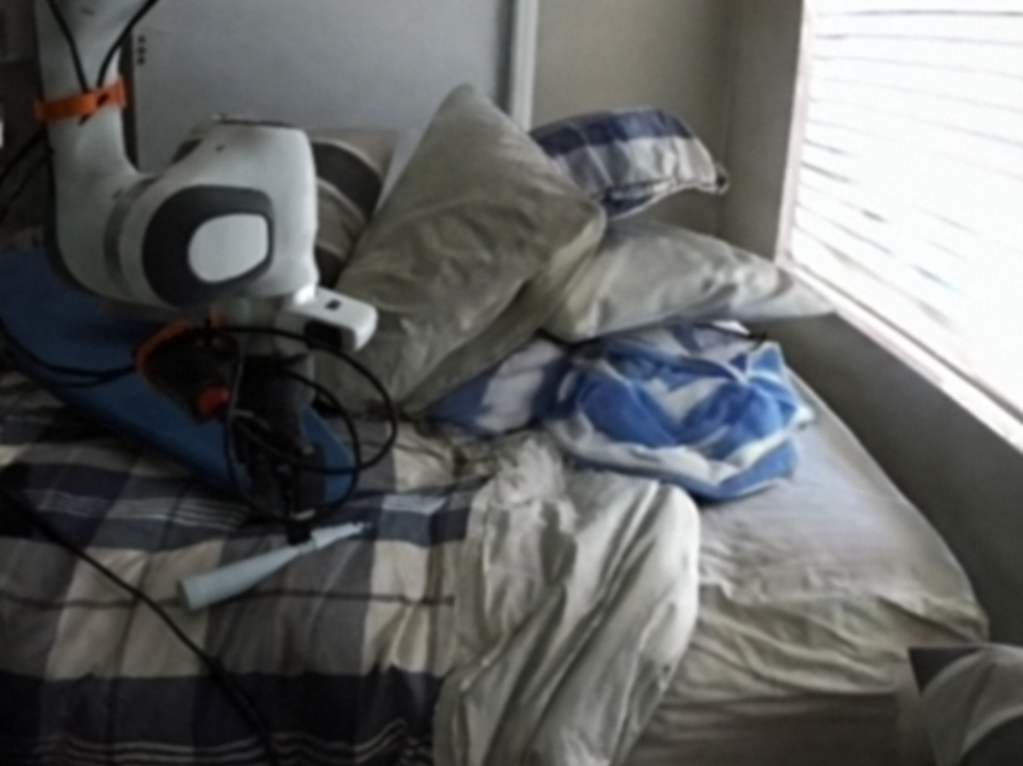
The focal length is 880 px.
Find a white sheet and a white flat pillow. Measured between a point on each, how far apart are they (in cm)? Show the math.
White sheet: at (541, 749), depth: about 69.2 cm
White flat pillow: at (648, 277), depth: about 117.3 cm
Gap across the image: about 52.9 cm
Depth gap = 117.3 - 69.2 = 48.1 cm
Total distance = sqrt(gap across the image^2 + depth gap^2) = sqrt(52.9^2 + 48.1^2) = 71.5 cm
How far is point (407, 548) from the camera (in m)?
0.845
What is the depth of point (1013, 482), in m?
0.956
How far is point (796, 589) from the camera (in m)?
0.831
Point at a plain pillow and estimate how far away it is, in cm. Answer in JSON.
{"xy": [483, 274], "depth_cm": 102.2}
